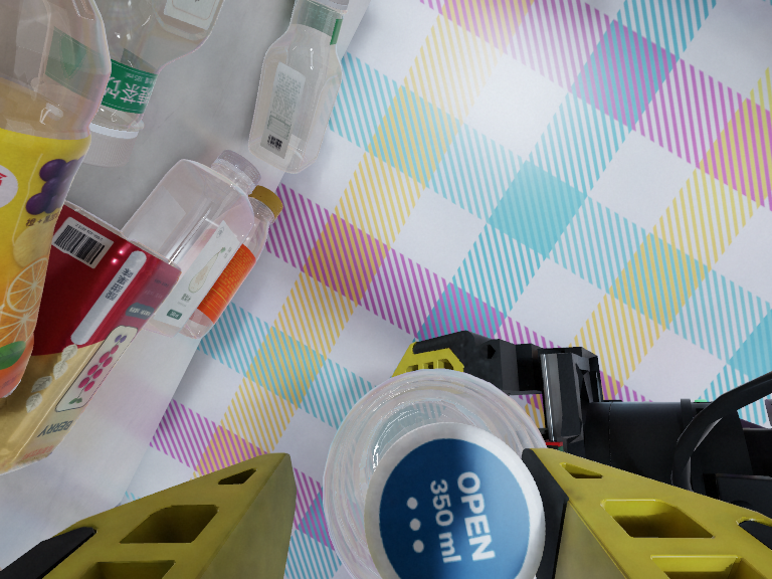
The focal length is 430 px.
**Say the depth of the clear tea bottle near (314, 63). [mm]**
348 mm

**Moving forward 200 mm along where it's aimed, does the hand stay short of the spot at pixel (71, 212)? (yes/no)**
no

**Where's the spot at pixel (297, 83) relative to you, gripper frame, all three ways? [mm]**
left by 84 mm, up by 80 mm and forward by 322 mm

**If you want to line up with the clear tea bottle near (314, 63), is it a left or a right move?**
left

**need the TCP aimed at the clear tea bottle near (314, 63), camera frame up or down?**
up

**Please give the three-axis offset from the jaws to the spot at pixel (179, 80). [mm]**
left by 144 mm, up by 81 mm and forward by 241 mm

**Relative to my gripper, is the spot at pixel (71, 212) on the left or the right?**
left

